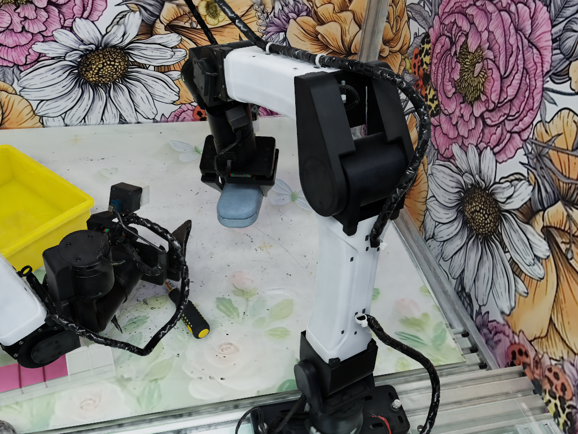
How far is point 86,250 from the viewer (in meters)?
0.64

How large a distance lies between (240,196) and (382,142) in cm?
35.0

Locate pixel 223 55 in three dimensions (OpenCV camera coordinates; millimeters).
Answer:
(-73, -181, 641)

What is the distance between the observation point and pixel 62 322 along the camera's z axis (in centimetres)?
61.8

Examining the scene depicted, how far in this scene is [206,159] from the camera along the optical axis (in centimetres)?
81.7

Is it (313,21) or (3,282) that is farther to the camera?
(313,21)

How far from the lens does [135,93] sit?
123.4cm

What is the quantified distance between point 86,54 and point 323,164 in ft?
2.76

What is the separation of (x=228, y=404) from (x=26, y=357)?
27.0 centimetres

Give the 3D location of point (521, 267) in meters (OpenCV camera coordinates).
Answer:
(0.342, 0.074, 0.841)

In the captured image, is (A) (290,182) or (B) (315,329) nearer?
(B) (315,329)

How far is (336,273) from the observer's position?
1.887 feet

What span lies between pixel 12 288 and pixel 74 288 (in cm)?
7.4

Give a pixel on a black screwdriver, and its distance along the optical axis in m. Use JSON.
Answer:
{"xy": [197, 319], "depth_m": 0.834}

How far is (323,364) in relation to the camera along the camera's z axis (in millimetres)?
645

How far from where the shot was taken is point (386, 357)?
2.782 feet

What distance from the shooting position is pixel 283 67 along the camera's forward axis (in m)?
0.56

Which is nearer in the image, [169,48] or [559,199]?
[559,199]
